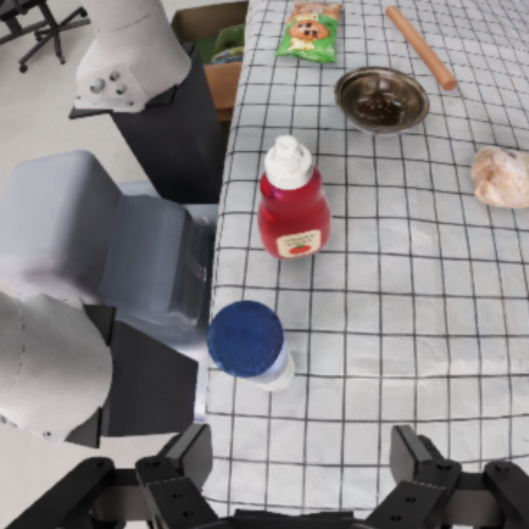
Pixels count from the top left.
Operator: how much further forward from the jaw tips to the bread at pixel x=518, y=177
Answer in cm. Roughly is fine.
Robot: 29
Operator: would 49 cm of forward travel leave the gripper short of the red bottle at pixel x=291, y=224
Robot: no
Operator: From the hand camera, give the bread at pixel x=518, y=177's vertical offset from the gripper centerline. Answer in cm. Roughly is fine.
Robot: up: 20
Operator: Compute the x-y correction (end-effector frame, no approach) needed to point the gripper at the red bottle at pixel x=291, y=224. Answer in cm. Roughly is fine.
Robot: left: 1, then up: 12
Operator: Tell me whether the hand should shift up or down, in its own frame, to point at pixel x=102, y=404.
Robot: down
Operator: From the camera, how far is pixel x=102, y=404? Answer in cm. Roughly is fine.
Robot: 38
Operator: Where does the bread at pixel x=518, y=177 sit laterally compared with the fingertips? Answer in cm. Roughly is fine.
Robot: right: 27
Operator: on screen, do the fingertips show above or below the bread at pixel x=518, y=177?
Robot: below
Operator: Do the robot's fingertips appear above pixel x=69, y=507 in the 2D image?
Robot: yes
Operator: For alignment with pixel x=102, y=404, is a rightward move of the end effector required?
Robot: no
